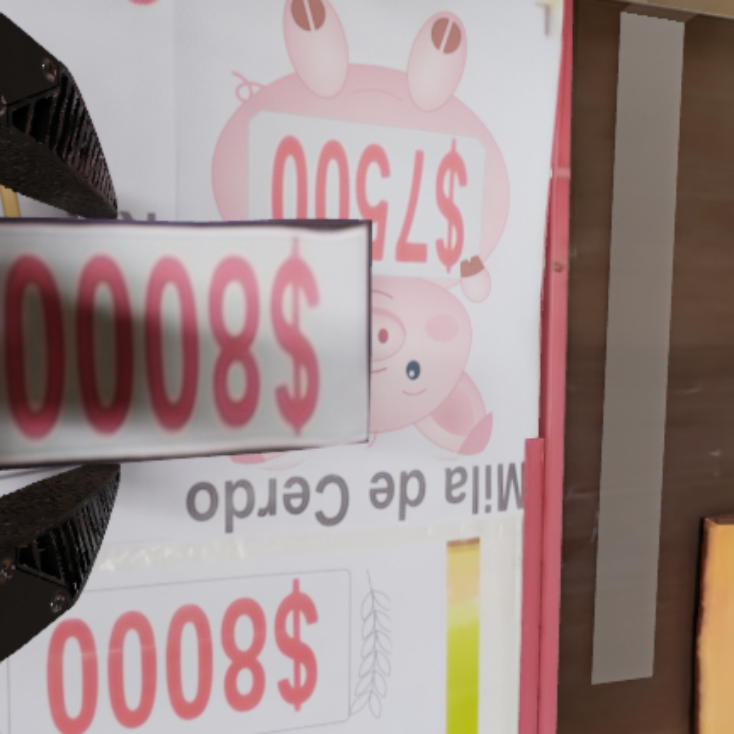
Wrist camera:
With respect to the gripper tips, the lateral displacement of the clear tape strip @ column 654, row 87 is 27.0 centimetres to the right.
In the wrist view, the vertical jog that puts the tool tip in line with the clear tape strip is 16.4 centimetres up.
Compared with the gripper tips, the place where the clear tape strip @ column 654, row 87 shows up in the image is higher.
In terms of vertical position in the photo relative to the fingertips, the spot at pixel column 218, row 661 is further down.
